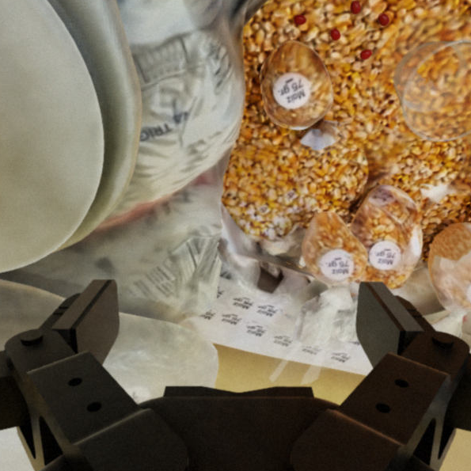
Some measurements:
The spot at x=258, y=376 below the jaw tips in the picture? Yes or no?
Yes.
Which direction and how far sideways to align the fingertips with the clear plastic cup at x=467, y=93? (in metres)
Roughly 0.192 metres to the right.
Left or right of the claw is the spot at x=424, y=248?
The answer is right.
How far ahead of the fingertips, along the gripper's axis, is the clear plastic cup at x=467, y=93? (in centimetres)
Looks like 22.1 centimetres.
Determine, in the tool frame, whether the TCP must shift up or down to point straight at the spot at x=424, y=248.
Move the gripper down.
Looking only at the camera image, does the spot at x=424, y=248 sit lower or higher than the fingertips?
In the camera image, the spot at x=424, y=248 appears higher than the fingertips.
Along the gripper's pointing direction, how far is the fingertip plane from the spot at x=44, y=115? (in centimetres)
About 1.2 centimetres along the axis.
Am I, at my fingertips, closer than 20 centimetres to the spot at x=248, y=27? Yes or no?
no
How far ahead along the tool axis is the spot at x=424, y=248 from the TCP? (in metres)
It's 0.318 metres.
